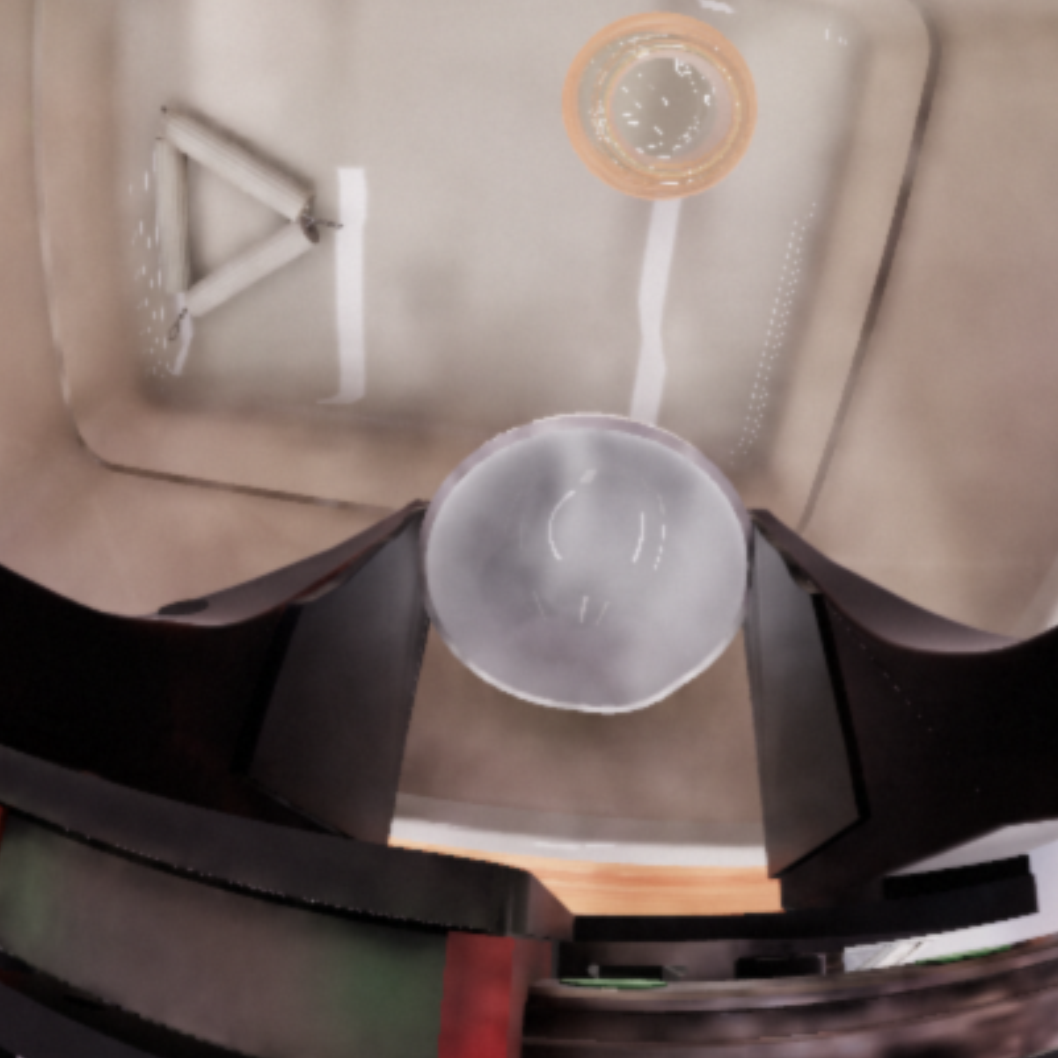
[request] Looking at the picture, what's the actual width of the bowl near (518,563), in centimeters? No need to be exact.
[reply] 6 centimeters
[request] How far off is the bowl near (518,563) from the grey clay triangle near (262,257), in centimeters? No need to be exact.
[reply] 14 centimeters
[request] Camera-to-grey clay triangle near (262,257) range, in centimeters? No need to be exact.
[reply] 21 centimeters
[request] Find the depth of the bowl near (518,563). Give it in centimeters. No need to be exact.
[reply] 15 centimeters
